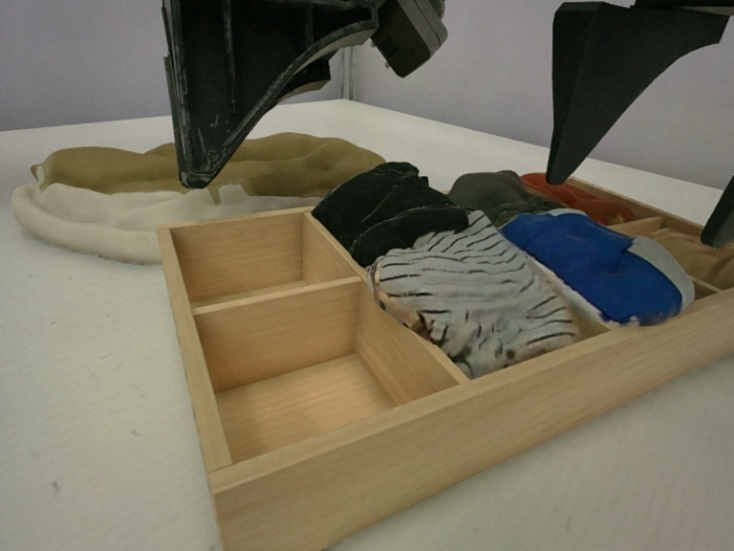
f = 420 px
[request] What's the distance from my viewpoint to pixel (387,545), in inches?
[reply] About 5.6 inches from the camera.
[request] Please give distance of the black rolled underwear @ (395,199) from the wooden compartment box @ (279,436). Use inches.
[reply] About 4.9 inches, straight-line.
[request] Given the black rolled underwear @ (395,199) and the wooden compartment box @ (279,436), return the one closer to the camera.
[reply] The wooden compartment box is in front.
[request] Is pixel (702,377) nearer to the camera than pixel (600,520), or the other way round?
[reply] That would be pixel (600,520).
